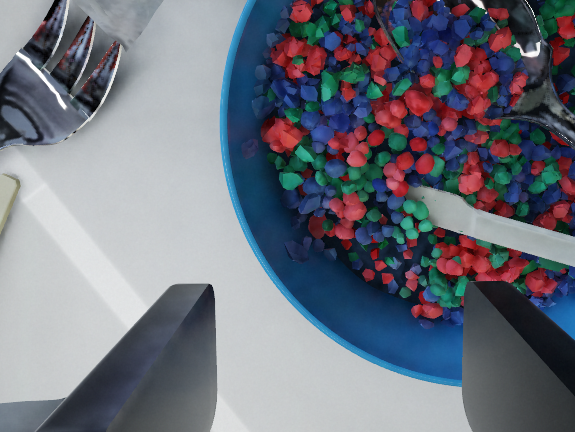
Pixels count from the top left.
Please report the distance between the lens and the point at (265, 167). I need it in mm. 179
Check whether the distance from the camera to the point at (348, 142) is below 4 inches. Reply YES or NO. NO.
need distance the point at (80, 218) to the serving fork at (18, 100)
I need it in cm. 5.9
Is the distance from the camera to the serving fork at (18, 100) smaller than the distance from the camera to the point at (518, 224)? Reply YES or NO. NO.
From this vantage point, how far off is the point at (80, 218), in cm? 24.0
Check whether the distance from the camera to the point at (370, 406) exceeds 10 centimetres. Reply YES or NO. YES.
